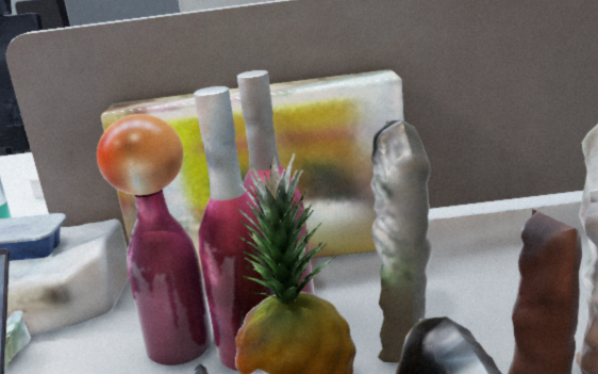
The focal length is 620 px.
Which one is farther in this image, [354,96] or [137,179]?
[354,96]

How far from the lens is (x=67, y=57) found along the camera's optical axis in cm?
82.2

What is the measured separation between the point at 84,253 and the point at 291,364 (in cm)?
36.9

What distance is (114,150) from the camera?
1.898 ft

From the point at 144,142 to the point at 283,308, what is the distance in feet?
0.663

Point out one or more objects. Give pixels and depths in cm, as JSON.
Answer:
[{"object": "bottle", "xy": [158, 278], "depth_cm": 62.5}, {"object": "orange", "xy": [121, 160], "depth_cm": 57.7}, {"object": "pineapple", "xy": [298, 320], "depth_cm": 53.3}, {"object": "brown packet", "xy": [548, 242], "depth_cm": 47.1}]

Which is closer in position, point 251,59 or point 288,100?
point 288,100

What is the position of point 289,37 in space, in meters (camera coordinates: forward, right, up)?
(0.828, -0.012, 0.200)

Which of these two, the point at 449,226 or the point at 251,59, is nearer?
the point at 251,59

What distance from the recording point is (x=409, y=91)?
86.2 cm

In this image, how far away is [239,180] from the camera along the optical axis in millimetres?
598

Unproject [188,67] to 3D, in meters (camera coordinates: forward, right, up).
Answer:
(0.835, -0.150, 0.162)

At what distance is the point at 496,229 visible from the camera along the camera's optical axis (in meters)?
0.888

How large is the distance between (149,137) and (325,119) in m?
0.275

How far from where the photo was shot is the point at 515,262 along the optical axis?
79.5 centimetres

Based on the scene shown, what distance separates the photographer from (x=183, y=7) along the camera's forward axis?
44.55 inches

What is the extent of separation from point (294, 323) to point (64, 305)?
0.360 metres

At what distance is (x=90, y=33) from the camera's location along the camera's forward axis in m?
0.813
